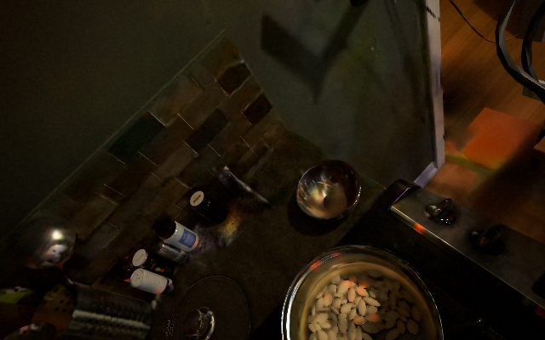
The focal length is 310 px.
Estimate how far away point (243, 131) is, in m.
0.692
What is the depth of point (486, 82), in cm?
162.6
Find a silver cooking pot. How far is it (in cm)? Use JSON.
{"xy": [295, 321], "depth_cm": 40.3}
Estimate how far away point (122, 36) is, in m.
0.475
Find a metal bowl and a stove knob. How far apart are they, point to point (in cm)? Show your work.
Metal bowl: at (333, 202), depth ~ 61.0 cm
Stove knob: at (438, 215), depth ~ 50.7 cm
Gap in the image plane ~ 15.3 cm
Depth gap = 61.0 - 50.7 = 10.3 cm
Total distance = sqrt(gap in the image plane**2 + depth gap**2) = sqrt(15.3**2 + 10.3**2) = 18.4 cm
